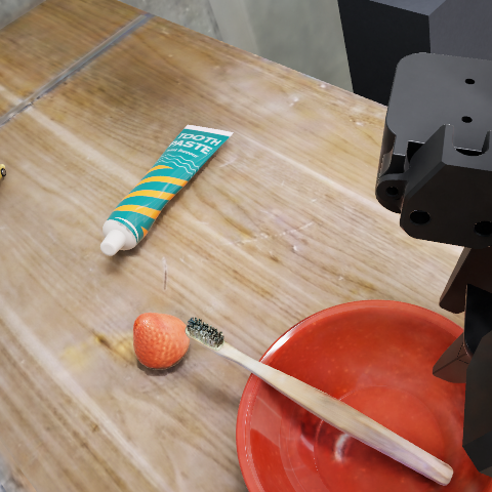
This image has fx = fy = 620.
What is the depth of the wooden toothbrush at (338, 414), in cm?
37.9
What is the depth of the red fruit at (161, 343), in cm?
47.9
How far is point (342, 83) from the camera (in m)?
1.53
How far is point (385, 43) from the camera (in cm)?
78.1
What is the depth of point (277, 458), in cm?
39.2
